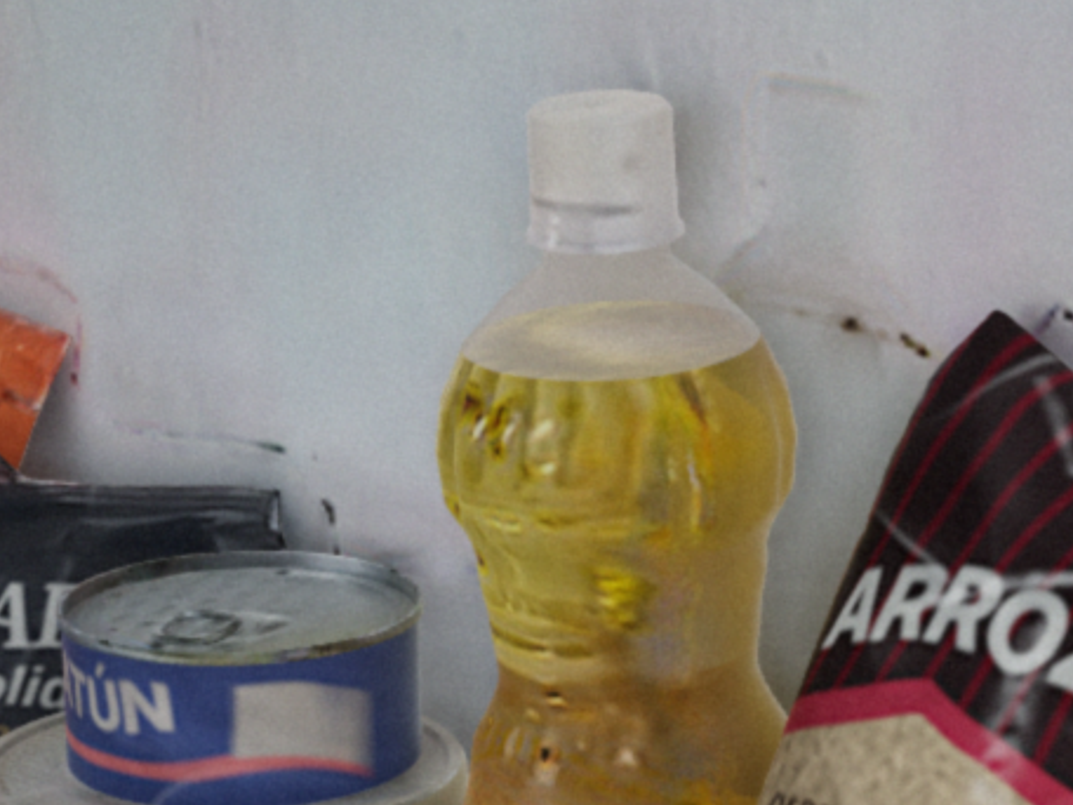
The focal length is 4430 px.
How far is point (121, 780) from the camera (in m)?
1.00
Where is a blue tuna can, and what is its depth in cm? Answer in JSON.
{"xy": [191, 662], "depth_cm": 98.9}
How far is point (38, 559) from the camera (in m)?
1.13
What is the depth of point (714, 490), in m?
0.94
